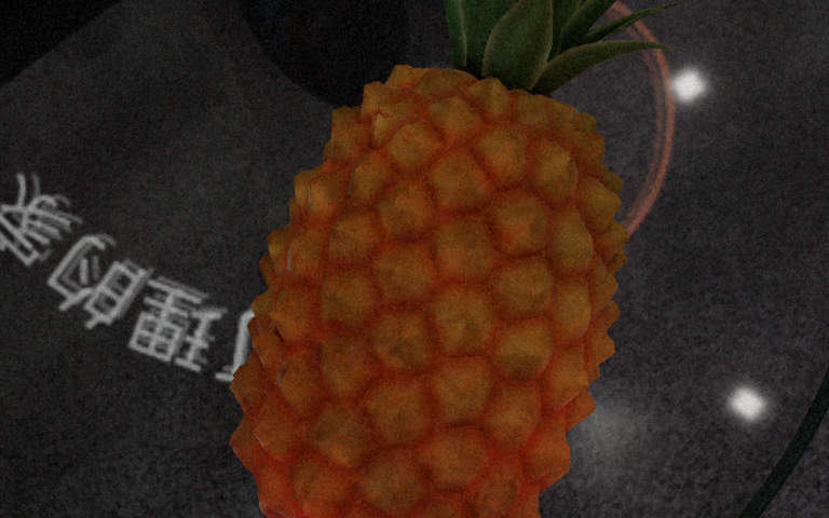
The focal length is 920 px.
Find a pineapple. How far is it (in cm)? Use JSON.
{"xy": [474, 335], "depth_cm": 21.1}
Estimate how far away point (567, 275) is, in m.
0.224
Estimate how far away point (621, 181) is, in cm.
24.7
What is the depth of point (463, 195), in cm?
21.3
